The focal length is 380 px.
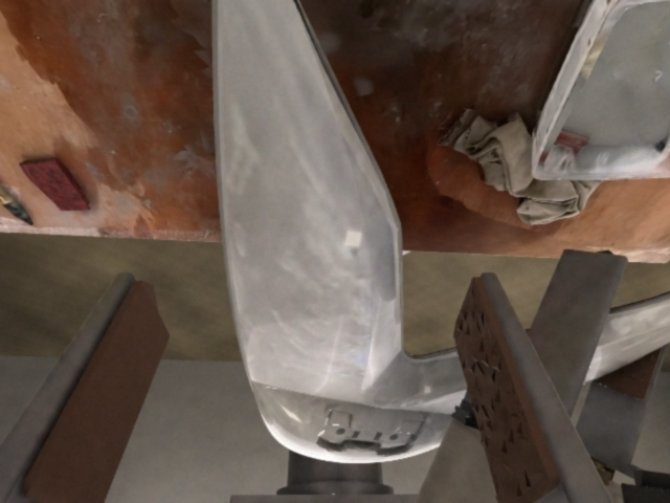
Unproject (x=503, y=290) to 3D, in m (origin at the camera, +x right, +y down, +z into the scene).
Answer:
(0.041, 0.010, 0.092)

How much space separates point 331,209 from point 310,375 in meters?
0.115

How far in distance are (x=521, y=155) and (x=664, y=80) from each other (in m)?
0.135

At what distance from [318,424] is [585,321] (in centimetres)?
15.4

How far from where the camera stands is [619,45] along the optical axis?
13.06 inches

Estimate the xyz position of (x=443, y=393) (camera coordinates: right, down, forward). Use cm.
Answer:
(6.4, 8.4, 22.2)

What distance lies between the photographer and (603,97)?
369 mm

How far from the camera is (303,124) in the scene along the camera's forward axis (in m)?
0.103

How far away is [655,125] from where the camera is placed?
15.44 inches

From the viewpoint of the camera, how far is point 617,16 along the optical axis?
0.277 meters

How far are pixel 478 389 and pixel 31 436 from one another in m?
0.092

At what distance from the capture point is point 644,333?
17.2cm

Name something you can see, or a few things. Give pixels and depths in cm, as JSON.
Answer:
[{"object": "grey wiping rag", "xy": [505, 141], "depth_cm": 40.2}]

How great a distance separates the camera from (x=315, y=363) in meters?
0.188

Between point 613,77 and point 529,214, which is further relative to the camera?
point 529,214

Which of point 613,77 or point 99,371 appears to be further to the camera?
point 613,77

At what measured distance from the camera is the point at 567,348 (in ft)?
0.539

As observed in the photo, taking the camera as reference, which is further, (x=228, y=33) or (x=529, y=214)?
(x=529, y=214)
